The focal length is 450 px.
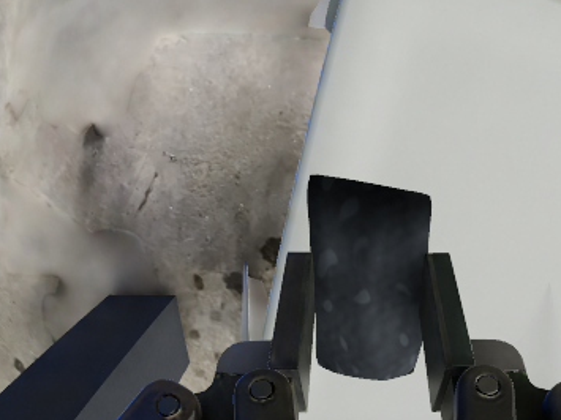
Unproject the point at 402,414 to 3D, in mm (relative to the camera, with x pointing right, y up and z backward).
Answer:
(78, -137, -271)

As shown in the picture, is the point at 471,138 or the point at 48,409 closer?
the point at 471,138

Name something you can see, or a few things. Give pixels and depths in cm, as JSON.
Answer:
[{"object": "dark rectangular slab", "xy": [357, 340], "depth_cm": 12.7}]

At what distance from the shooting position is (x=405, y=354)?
0.427 feet

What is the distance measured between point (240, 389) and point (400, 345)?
6.3 cm

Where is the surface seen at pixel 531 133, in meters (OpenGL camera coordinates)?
(0.139, 0.044, -0.221)

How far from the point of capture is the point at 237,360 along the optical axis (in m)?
0.096

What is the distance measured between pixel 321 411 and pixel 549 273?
0.172 metres

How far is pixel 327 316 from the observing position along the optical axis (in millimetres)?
128

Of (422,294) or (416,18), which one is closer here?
(422,294)

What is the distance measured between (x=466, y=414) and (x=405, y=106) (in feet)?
0.607

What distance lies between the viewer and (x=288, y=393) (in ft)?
0.271

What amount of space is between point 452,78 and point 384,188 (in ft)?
0.469

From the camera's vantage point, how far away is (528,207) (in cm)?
23.0

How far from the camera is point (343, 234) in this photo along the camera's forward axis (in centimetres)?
12.0

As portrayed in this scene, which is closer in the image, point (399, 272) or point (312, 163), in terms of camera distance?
point (399, 272)

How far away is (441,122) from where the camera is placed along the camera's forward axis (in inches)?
8.95

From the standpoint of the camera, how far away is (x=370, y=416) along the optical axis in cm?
27.4
